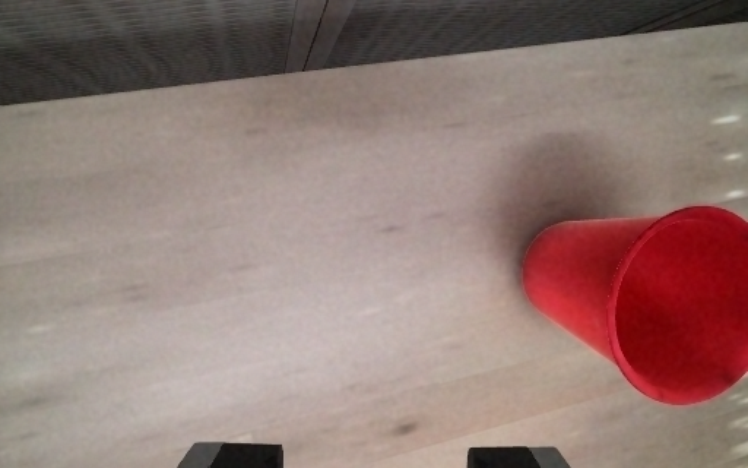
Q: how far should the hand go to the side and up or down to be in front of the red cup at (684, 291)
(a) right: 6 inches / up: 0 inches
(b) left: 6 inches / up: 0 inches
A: a
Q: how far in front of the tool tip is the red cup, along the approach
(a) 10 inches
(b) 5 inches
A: b
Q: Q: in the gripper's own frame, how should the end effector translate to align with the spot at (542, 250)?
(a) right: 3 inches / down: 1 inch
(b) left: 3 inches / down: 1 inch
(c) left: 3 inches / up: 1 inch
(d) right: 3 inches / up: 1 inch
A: d
